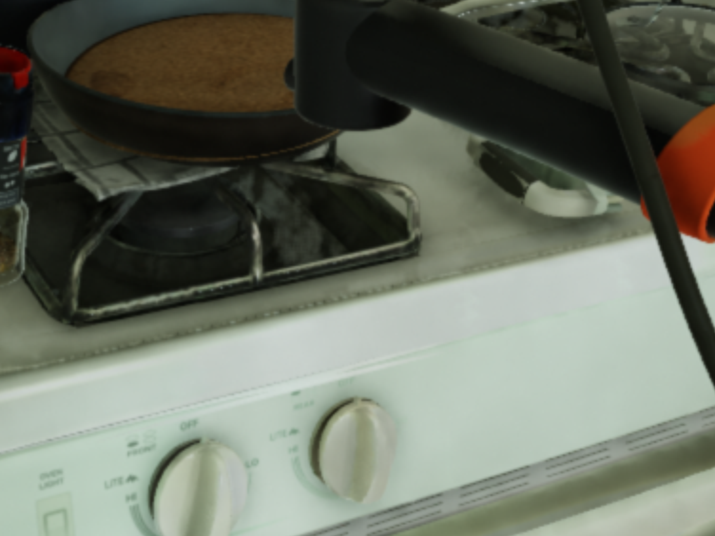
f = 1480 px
Prompt: Estimate how far from the lens the point at (x=428, y=35) is.
A: 0.365 m
B: 0.253 m
Response: A

Prompt: How far off is the point at (x=57, y=257) from whoever took this picture?
A: 0.507 m
B: 0.849 m
Response: B

Prompt: Tell me the distance from the viewpoint to the burner knob at pixel (x=345, y=430).
A: 0.770 m
B: 0.391 m
Response: A

Prompt: Next: the grey frying pan at pixel (x=97, y=113) or the point at (x=660, y=479), which is closer to the camera?
A: the grey frying pan at pixel (x=97, y=113)
B: the point at (x=660, y=479)
Response: A

Prompt: distance camera the point at (x=160, y=170)
A: 1.742 m
B: 3.724 m
C: 0.815 m
D: 0.381 m
Response: C

Prompt: distance from camera to the point at (x=653, y=455)?
A: 0.442 m
B: 0.926 m
Response: B

Prompt: How far does the point at (x=335, y=375) lie from the point of view of this shot?
A: 0.549 m
B: 0.777 m
Response: B

Prompt: Could you estimate how far the point at (x=153, y=386) is from the camera?
A: 0.484 m
B: 1.616 m
C: 1.081 m
D: 0.723 m
Response: D

